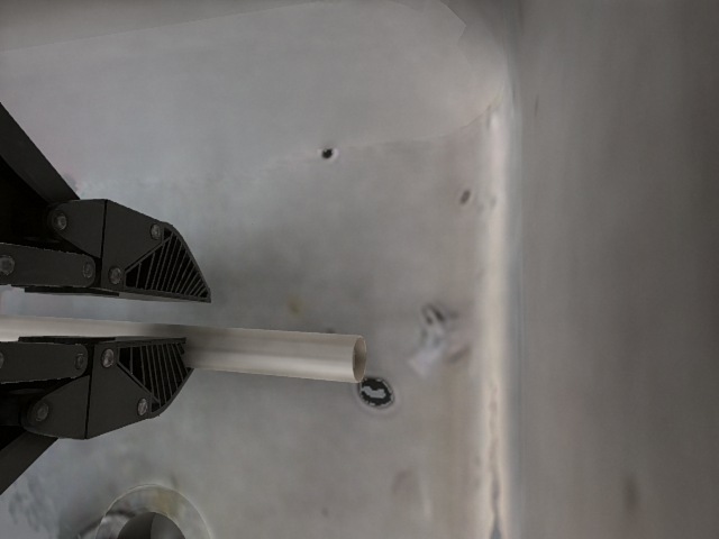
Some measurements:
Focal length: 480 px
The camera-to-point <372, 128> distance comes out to 19.9 centimeters.
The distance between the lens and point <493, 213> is 16.9 centimeters.
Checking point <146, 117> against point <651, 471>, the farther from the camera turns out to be point <146, 117>.
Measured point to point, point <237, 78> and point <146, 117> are 5.0 centimeters apart.
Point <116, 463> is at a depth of 21.6 centimeters.
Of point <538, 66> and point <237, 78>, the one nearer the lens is point <538, 66>.
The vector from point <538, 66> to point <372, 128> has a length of 8.8 centimeters.
